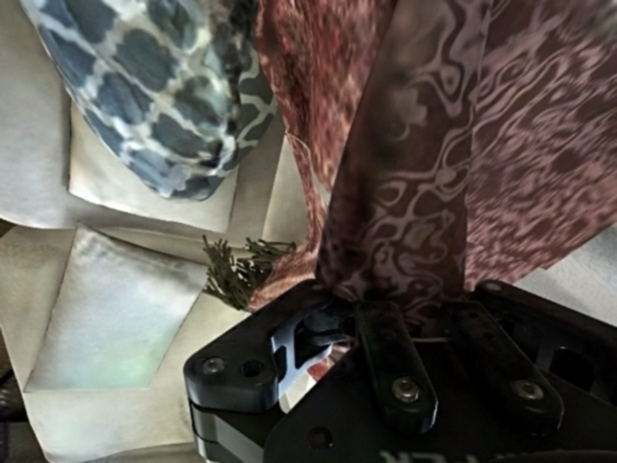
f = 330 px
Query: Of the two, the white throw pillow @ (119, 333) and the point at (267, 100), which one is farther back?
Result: the white throw pillow @ (119, 333)
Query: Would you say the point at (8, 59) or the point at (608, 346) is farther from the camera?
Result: the point at (8, 59)
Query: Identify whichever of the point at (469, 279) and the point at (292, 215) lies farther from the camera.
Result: the point at (292, 215)
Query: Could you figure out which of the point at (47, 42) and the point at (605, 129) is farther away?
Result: the point at (47, 42)
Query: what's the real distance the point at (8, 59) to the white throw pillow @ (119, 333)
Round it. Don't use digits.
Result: sixty-two centimetres
